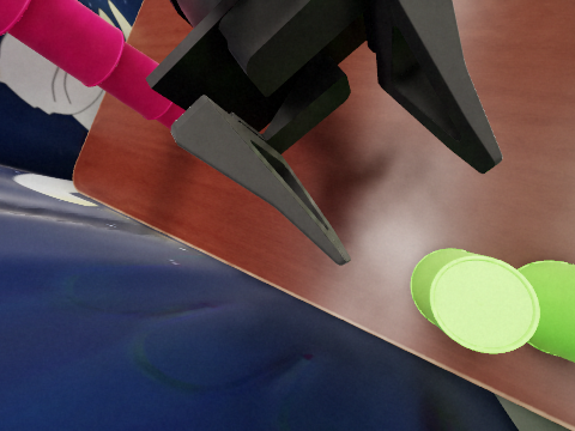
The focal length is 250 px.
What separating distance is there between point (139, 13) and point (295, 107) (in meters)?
0.51

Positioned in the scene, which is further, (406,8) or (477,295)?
(477,295)

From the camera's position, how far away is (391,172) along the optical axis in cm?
21.7

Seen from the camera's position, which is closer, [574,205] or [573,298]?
[573,298]

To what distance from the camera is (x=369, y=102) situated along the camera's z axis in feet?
0.78

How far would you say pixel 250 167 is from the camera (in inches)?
3.58

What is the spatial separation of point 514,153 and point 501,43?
9.7cm

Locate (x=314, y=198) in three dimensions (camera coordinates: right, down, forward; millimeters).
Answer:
(28, -17, 245)

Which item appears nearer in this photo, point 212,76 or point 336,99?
point 212,76

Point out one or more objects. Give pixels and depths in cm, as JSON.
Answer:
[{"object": "pink cup", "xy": [78, 49], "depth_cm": 21.5}]

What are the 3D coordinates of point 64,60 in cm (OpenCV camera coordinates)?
(-17.5, -12.3, 21.8)

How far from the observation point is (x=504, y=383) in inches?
6.17

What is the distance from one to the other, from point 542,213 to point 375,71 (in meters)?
0.18

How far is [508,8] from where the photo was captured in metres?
0.20

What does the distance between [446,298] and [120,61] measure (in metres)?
0.31

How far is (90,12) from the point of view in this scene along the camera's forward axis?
219 mm

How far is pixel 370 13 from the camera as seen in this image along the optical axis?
0.10m

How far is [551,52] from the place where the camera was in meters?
0.18
